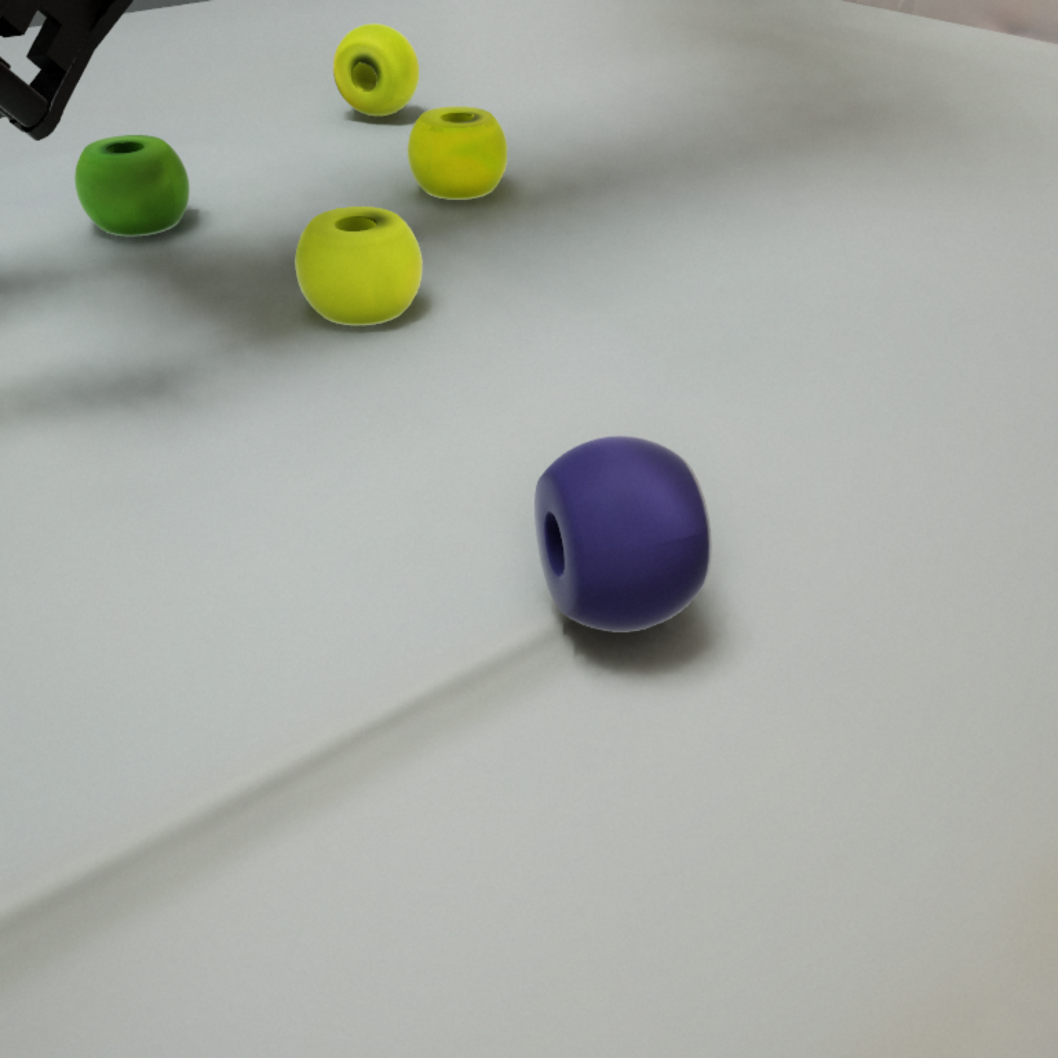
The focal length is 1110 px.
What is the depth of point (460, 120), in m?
0.316
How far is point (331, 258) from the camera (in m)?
0.239
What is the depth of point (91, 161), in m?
0.280
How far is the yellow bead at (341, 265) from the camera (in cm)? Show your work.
Actual size ≈ 2.8 cm
Endpoints: (294, 265), (421, 265)
Apparent size = 421 − 294 = 127 px
Distance = focal length × actual size ÷ apparent size = 1110 × 2.8 ÷ 127 = 24.5 cm
